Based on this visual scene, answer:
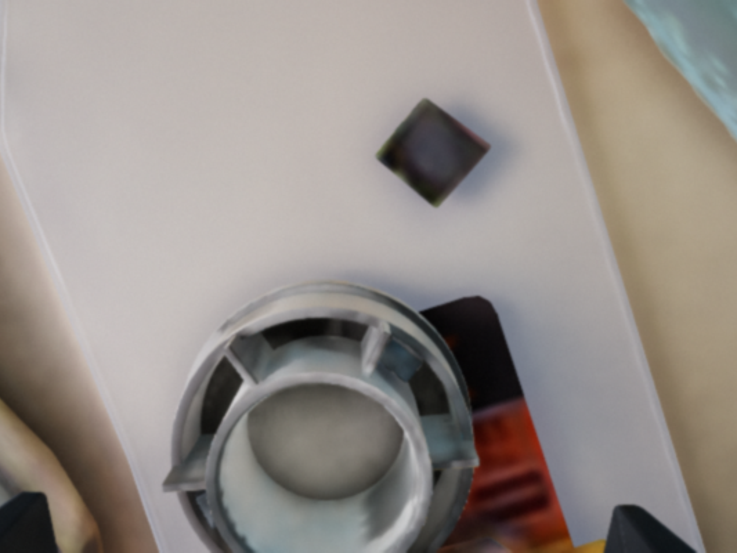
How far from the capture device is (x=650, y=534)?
96 mm

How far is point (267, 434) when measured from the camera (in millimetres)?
148

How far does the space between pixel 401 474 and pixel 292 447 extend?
0.021 metres

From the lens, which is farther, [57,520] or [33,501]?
[57,520]

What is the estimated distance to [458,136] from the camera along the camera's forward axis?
0.143 metres

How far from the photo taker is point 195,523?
13.2cm

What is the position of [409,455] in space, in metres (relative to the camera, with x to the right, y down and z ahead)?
(0.007, 0.028, 0.135)

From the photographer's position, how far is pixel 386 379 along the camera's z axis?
128 millimetres

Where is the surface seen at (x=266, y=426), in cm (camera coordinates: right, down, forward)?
(-1.8, 2.6, 14.8)

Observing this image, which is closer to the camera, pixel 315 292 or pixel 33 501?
pixel 33 501

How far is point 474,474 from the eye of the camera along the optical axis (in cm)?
15.3

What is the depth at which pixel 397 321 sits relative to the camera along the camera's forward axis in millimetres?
133

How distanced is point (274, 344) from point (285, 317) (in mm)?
17

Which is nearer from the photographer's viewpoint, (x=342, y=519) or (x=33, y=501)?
(x=33, y=501)

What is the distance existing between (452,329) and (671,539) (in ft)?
0.199

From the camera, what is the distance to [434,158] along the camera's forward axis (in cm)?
14.4

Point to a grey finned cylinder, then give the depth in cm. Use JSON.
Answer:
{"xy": [365, 407], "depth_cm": 14.8}

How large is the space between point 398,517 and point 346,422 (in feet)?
0.082
